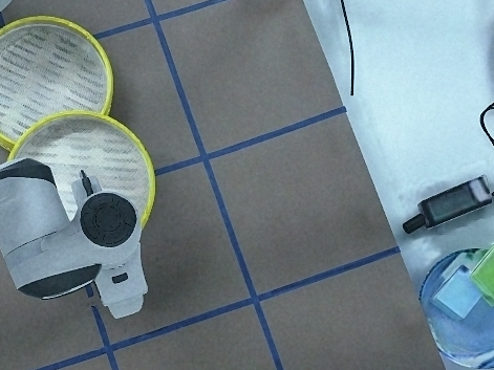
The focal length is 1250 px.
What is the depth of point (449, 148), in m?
2.084
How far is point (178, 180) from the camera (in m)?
1.987
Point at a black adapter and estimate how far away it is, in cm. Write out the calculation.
Position in the image: (463, 194)
Endpoints: (402, 223), (488, 188)
Size in the image = √((488 - 402)² + (223 - 188)²) = 93 px
Actual size ≈ 15.1 cm
Distance = focal length · actual size / size in the image = 1250 · 15.1 / 93 = 203.0 cm
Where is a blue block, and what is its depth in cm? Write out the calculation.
Position in the image: (457, 297)
Endpoints: (444, 312), (469, 279)
Size in the image = √((469 - 444)² + (312 - 279)²) = 41 px
Actual size ≈ 6.4 cm
Distance = focal length · actual size / size in the image = 1250 · 6.4 / 41 = 195.1 cm
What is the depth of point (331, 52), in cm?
212.1
